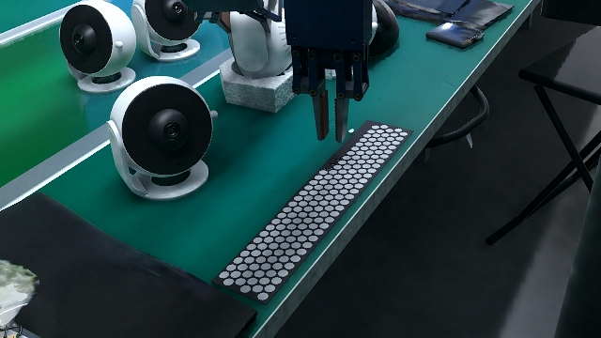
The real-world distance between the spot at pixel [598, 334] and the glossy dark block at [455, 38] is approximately 2.4 feet.
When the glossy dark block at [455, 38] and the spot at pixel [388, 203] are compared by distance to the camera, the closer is the glossy dark block at [455, 38].
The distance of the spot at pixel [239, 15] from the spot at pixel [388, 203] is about 3.8 feet.
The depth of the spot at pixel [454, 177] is 6.4 feet.
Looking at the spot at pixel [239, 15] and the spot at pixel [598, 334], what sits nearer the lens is the spot at pixel [598, 334].
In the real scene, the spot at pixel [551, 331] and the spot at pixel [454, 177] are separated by 2.1 feet, point to point.
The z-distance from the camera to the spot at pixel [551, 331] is 4.7 feet.
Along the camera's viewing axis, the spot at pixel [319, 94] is 2.2 feet out.
